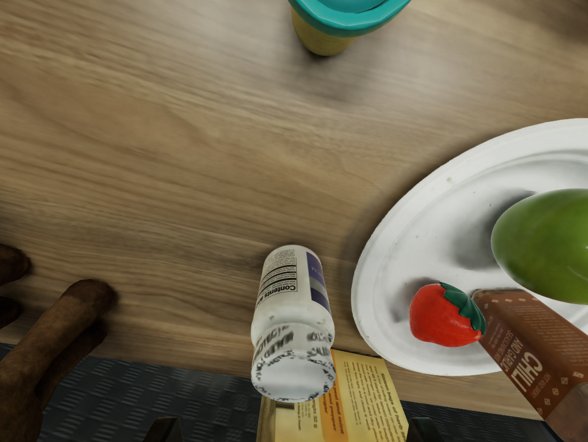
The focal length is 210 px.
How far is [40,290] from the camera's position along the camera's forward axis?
0.18 m

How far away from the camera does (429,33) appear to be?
0.368ft

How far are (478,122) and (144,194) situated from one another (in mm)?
219

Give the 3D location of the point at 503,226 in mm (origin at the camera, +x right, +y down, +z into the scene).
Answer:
(127, 3, 130)

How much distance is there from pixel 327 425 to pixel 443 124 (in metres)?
0.22

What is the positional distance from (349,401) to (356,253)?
0.12 meters

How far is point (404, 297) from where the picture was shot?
0.18 m

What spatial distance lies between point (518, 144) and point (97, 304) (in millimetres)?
297

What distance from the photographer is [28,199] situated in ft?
0.48

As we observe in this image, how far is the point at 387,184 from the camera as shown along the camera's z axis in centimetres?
14.5

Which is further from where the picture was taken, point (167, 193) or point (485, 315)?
point (485, 315)

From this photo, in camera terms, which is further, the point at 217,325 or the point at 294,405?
the point at 217,325

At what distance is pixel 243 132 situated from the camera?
5.15 inches

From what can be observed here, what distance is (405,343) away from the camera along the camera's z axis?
188mm

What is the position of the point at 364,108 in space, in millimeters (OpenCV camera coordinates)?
(41, -66, 126)

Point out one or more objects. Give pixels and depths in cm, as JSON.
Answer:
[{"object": "green toy", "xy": [582, 233], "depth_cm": 10.0}, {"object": "red toy", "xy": [431, 307], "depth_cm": 15.0}]

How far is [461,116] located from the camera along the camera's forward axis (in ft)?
0.42

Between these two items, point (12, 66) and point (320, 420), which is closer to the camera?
point (12, 66)
